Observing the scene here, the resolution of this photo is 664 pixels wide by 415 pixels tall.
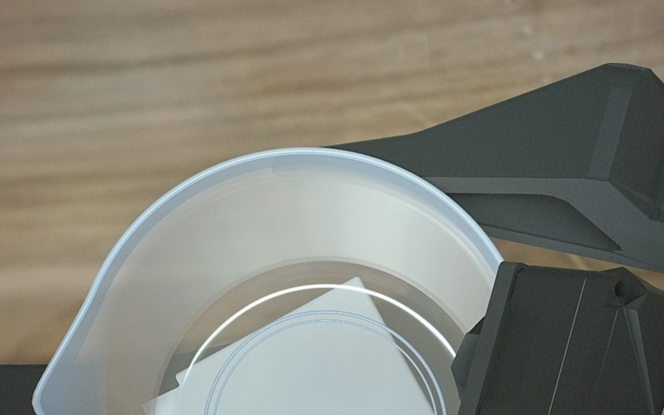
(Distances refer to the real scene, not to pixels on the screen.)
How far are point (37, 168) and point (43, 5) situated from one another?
0.125ft

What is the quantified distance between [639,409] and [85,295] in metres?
0.287

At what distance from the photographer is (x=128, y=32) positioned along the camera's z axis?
0.627 m

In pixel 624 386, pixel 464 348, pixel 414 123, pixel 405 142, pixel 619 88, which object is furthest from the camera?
pixel 414 123

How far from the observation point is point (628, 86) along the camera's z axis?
0.430 m

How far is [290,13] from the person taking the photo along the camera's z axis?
62.6 cm

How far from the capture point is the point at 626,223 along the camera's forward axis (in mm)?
454

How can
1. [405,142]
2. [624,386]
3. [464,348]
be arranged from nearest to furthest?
[624,386], [464,348], [405,142]

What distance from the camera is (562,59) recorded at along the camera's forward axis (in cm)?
62.2

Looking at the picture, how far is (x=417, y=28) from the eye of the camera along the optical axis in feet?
2.048

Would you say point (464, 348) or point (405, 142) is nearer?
point (464, 348)

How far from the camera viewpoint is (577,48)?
622mm

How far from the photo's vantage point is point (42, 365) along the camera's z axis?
54.7 cm

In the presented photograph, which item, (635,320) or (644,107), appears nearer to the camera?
(635,320)

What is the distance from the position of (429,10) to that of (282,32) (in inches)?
1.33

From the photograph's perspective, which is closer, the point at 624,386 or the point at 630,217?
the point at 624,386

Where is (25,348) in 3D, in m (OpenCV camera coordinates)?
(-0.069, 0.032, 0.615)

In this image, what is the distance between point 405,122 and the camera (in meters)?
0.621

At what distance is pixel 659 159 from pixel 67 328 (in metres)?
0.207

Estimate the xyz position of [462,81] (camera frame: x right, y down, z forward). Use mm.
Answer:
(30, -28, 622)

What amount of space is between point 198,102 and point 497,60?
6.9 centimetres

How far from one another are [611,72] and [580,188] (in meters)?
0.019

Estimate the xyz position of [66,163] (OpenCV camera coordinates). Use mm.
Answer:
(-60, -10, 622)
